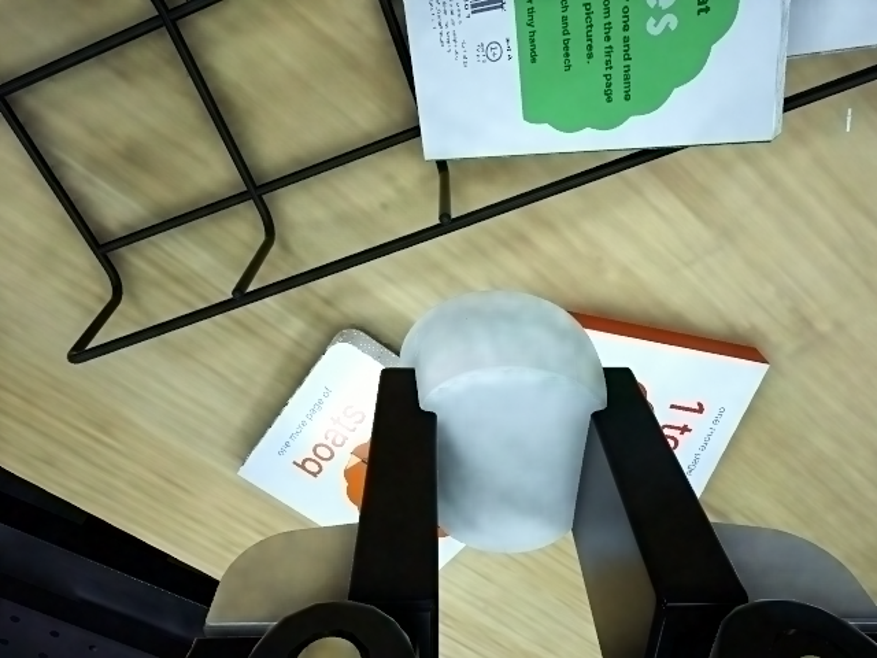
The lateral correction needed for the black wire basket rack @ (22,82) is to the left.
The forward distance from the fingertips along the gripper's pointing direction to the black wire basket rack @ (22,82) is 150 mm.
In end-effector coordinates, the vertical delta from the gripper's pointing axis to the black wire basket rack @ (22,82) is 32 mm up.
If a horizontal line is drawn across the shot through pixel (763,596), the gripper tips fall above it.
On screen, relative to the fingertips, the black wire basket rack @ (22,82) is higher.
